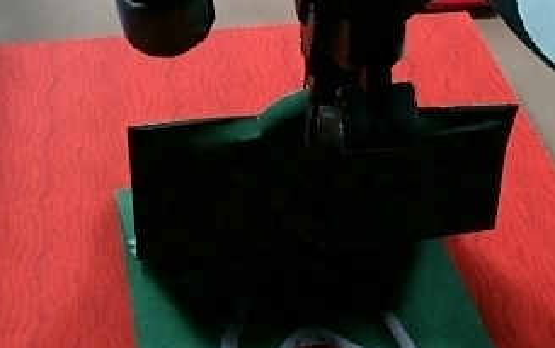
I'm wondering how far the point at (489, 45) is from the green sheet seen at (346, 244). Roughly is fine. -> roughly 20 in
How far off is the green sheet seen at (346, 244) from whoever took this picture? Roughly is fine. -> roughly 27 in
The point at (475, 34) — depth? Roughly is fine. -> roughly 40 in
